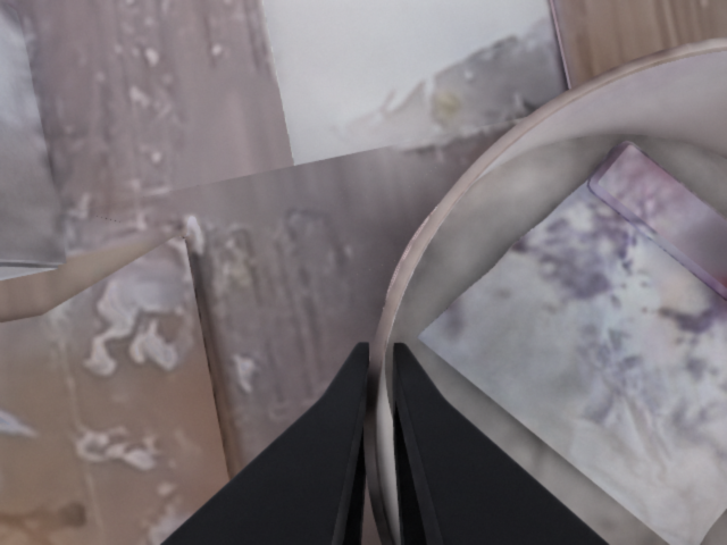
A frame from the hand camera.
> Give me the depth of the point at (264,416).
Maybe 22.6 cm.
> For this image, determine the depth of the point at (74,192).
Around 23.3 cm.
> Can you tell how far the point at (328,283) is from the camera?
I'd estimate 22.6 cm.
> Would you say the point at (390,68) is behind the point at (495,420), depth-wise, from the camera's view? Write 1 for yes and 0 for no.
1
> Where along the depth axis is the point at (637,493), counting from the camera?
About 15.1 cm.
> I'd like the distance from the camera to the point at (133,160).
Depth: 23.2 cm.
